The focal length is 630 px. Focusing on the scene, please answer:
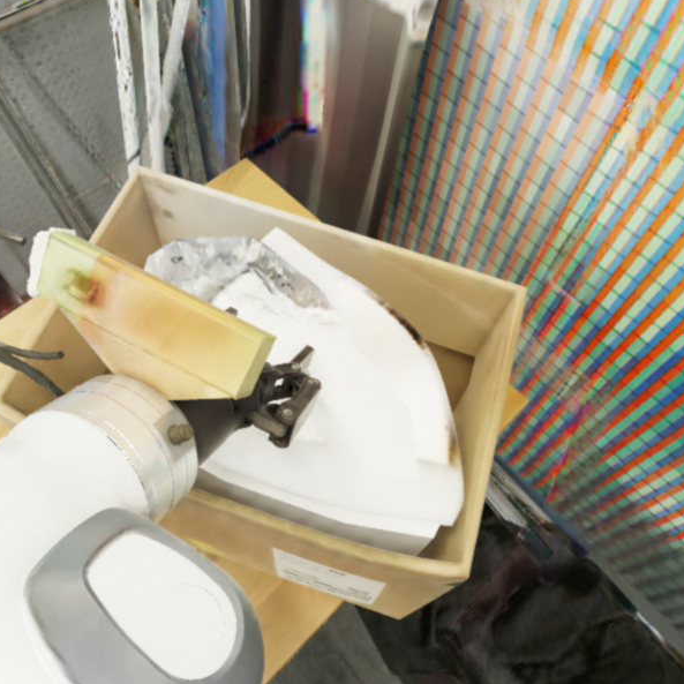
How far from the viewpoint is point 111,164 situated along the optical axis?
161.7 centimetres

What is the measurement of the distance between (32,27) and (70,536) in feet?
4.25

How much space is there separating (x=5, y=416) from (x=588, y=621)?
1.47m

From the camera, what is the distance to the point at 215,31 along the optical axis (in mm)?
1494

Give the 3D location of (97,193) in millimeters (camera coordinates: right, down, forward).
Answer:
(-634, -385, 1655)

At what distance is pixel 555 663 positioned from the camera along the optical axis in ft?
4.75

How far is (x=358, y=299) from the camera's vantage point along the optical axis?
1.870 feet

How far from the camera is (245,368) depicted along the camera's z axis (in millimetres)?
321

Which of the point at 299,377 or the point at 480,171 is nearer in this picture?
the point at 299,377

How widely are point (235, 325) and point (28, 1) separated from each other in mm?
1199

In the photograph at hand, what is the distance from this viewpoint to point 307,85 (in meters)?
1.12

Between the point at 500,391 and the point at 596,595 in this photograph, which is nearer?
the point at 500,391

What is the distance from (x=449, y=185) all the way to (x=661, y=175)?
40.2cm

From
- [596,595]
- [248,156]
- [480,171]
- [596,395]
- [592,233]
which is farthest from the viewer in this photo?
[596,595]

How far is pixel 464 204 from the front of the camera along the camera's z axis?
3.730 ft

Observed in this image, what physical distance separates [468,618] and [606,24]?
1259 millimetres

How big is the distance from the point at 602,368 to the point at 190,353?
93.8 cm

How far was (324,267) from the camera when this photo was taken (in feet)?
1.89

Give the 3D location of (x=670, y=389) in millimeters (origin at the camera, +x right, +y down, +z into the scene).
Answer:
(533, 77, 1004)

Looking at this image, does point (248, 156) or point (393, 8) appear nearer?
point (393, 8)

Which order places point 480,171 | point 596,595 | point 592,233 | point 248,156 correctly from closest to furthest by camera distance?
point 592,233, point 480,171, point 248,156, point 596,595

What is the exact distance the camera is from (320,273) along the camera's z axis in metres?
0.57

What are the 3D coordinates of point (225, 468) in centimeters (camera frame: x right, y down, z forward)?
(-9.6, 10.5, 51.6)
